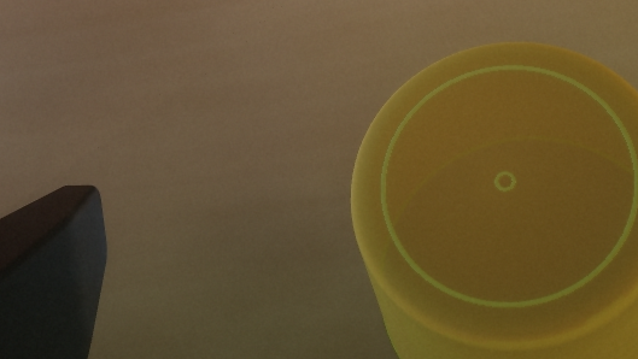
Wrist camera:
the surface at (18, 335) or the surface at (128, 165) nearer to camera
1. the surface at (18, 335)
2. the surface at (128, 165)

1

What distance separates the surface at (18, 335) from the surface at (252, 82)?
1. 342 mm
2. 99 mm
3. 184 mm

3

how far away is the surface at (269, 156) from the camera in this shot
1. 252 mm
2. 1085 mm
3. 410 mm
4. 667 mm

1

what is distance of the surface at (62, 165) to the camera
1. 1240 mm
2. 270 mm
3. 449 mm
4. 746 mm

2

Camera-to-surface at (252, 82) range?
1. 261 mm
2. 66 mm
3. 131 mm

1

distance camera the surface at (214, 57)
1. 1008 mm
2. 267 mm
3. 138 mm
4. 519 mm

2

